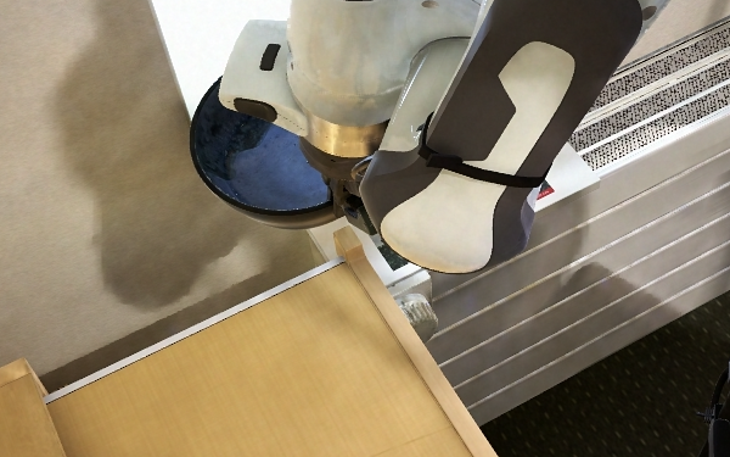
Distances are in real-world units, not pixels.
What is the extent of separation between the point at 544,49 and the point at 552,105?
3.5 centimetres

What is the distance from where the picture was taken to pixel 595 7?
44.6 centimetres

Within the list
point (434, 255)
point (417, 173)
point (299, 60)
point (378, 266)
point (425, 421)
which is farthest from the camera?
point (378, 266)

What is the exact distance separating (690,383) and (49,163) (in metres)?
1.116

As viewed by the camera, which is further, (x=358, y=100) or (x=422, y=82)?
(x=358, y=100)

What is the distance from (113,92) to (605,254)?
64.8 centimetres

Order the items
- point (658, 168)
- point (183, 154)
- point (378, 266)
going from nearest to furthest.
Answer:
point (183, 154)
point (378, 266)
point (658, 168)

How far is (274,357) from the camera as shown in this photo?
3.287 ft

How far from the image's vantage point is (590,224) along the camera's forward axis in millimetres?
1259

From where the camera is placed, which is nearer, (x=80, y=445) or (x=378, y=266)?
(x=80, y=445)

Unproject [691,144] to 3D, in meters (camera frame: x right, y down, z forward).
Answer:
(0.369, -0.095, 1.243)

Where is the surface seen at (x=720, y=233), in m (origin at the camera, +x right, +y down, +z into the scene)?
(0.469, 0.006, 1.447)

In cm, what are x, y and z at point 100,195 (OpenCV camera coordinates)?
(-24.6, -3.1, 102.9)

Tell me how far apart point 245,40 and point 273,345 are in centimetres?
35.0

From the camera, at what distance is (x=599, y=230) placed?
1.279 meters

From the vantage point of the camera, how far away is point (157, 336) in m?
1.226

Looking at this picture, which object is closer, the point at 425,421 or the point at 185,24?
the point at 425,421

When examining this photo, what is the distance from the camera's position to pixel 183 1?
1.179m

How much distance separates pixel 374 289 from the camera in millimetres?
1033

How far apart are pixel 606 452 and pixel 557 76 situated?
4.177ft

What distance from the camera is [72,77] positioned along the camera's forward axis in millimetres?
917

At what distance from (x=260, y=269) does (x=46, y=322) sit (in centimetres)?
23.9

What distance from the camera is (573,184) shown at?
3.919ft
